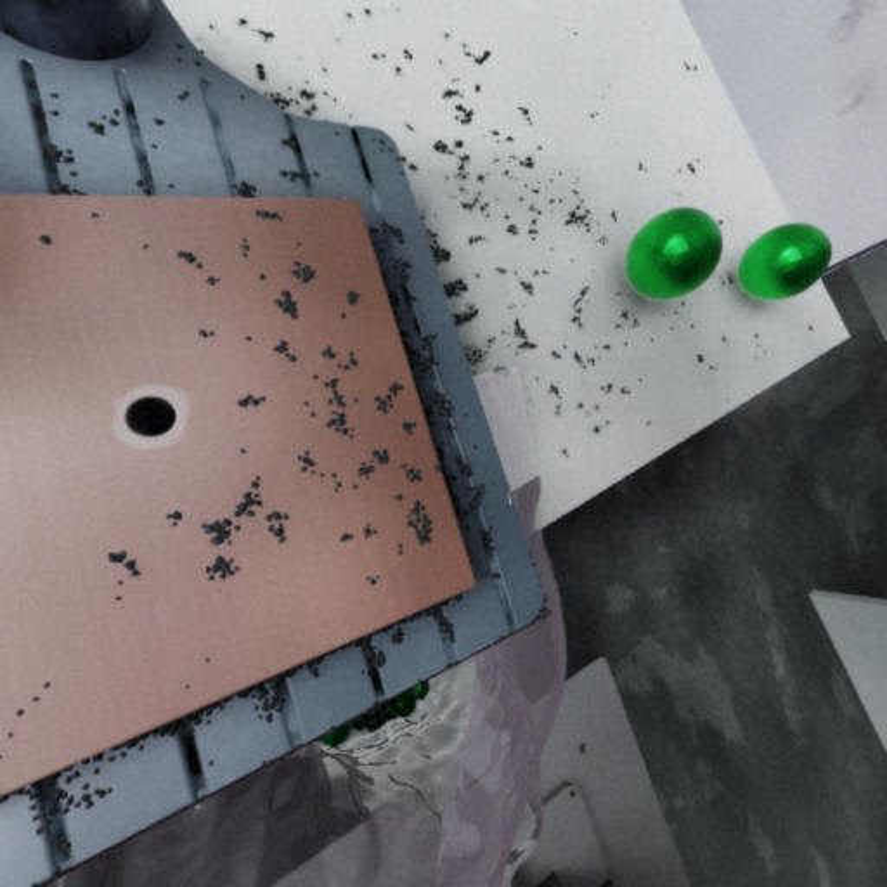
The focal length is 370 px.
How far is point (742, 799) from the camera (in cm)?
95.1
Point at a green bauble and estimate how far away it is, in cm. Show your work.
Pixel: (659, 245)
Endpoints: (644, 225), (703, 284)
Span in the image = sqrt((703 - 644)^2 + (284 - 225)^2) = 83 px
True span: about 3.6 cm
Depth = focal length * true span / span in the image = 370 * 3.6 / 83 = 16.0 cm
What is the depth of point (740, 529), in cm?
114.2
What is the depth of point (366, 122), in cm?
15.2
